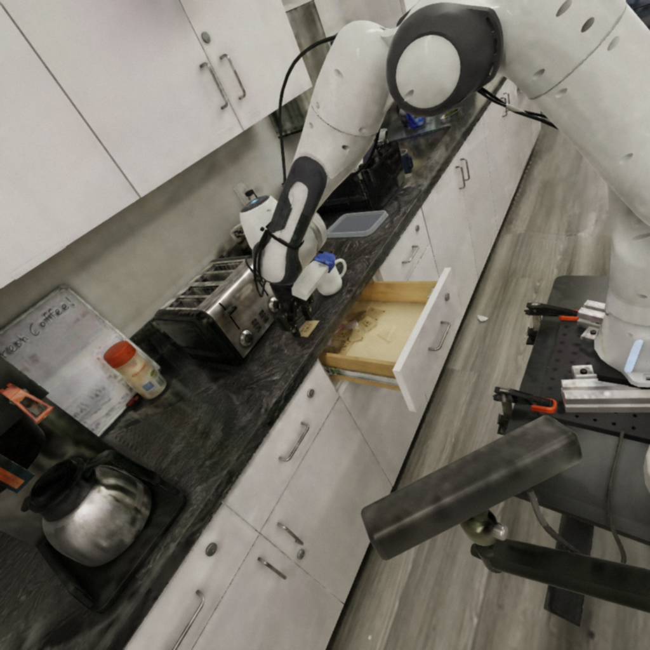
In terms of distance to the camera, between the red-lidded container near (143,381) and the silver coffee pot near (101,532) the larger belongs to the red-lidded container.
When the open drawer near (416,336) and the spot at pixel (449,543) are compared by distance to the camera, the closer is the open drawer near (416,336).
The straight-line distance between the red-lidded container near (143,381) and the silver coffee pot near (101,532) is 17.2 inches.
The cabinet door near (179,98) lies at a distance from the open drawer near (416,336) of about 33.0 inches.
